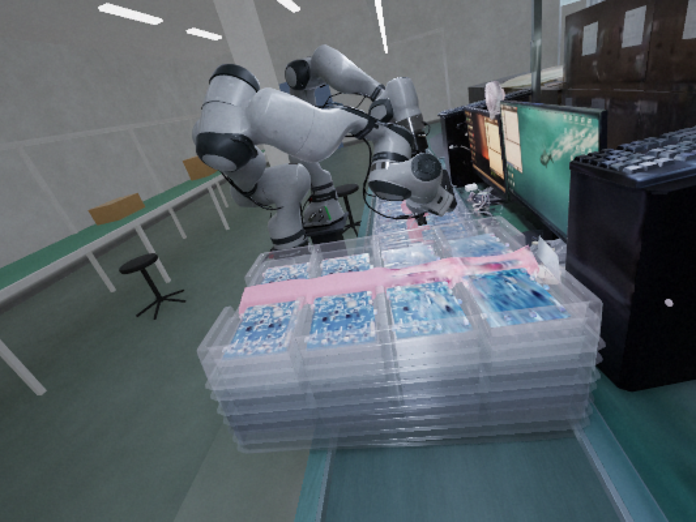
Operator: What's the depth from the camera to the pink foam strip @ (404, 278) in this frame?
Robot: About 60.8cm
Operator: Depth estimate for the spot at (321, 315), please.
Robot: About 56.8cm
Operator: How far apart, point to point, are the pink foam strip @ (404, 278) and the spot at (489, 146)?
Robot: About 94.8cm
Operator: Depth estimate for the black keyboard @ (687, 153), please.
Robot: About 43.7cm
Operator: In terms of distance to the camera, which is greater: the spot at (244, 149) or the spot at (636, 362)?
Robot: The spot at (244, 149)
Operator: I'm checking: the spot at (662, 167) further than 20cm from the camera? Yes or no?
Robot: Yes
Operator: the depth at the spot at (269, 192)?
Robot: About 95.5cm
